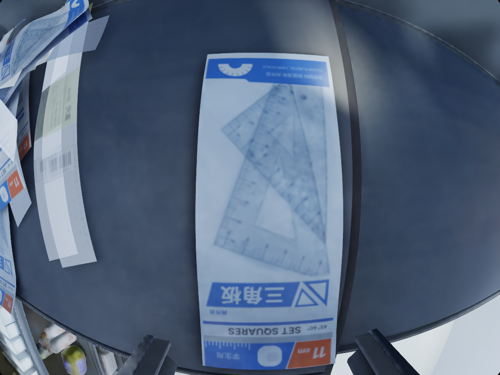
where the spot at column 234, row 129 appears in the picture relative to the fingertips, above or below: above
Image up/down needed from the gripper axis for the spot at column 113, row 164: up
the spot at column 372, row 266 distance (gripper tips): 8.0 centimeters
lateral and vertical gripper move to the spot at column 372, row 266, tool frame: 7.2 centimeters right and 2.3 centimeters up
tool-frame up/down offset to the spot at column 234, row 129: 10.4 centimeters up
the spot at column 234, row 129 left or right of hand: left
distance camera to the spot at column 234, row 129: 10.7 centimeters
